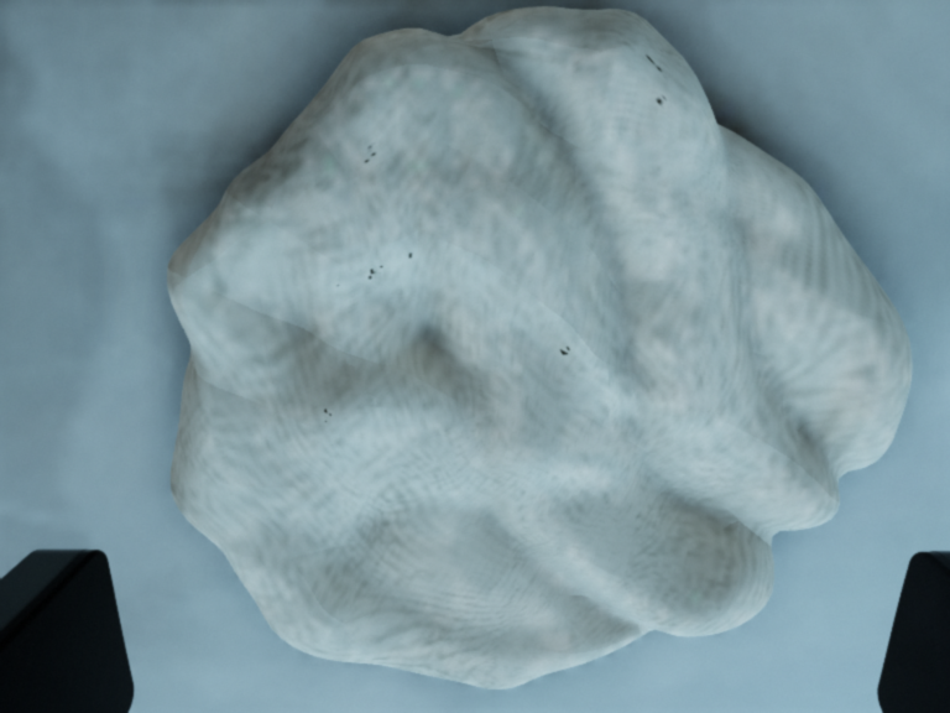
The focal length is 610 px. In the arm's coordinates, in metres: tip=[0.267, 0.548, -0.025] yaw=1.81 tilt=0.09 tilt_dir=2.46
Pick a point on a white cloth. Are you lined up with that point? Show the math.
White cloth: pixel (485, 389)
Spot straight below the gripper: (472, 409)
Gap right in the image ~ 0.003 m
Gap up in the image ~ 0.005 m
Image right, in the arm's axes = (cos(yaw), sin(yaw)) = (cos(1.81), sin(1.81)) = (-0.237, 0.972)
Image up, in the arm's axes = (-sin(yaw), cos(yaw)) = (-0.972, -0.237)
Move = gap right * image right + gap up * image up = 0.003 * (-0.237, 0.972) + 0.005 * (-0.972, -0.237) = (-0.006, 0.002) m
Goal = tip + move = (0.267, 0.548) + (-0.006, 0.002) = (0.261, 0.550) m
Length of the move = sqrt((-0.006)**2 + 0.002**2) = 0.006 m
Lined up (within 0.02 m)? 0.006 < 0.02, so yes
